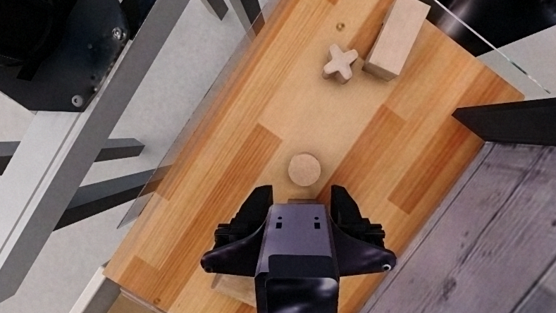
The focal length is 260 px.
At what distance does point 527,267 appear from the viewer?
0.454ft

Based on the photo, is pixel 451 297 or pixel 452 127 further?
pixel 452 127

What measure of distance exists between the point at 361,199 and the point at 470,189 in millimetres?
96

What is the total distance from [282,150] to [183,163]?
0.098 meters

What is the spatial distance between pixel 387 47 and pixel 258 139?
13.9cm

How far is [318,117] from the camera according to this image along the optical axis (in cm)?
25.1

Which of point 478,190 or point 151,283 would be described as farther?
point 151,283

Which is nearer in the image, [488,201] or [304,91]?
[488,201]

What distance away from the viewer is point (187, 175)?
267 millimetres

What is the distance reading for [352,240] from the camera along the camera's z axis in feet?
0.419

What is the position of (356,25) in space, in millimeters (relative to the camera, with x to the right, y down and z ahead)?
(73, -121, 240)

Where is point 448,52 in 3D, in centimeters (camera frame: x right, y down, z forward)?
(15.9, -9.7, 23.4)

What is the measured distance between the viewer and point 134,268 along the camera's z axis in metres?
0.282

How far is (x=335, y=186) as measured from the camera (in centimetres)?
18.5

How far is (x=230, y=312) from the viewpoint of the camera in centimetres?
27.7

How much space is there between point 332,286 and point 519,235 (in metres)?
0.155

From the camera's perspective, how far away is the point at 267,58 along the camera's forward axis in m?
0.250
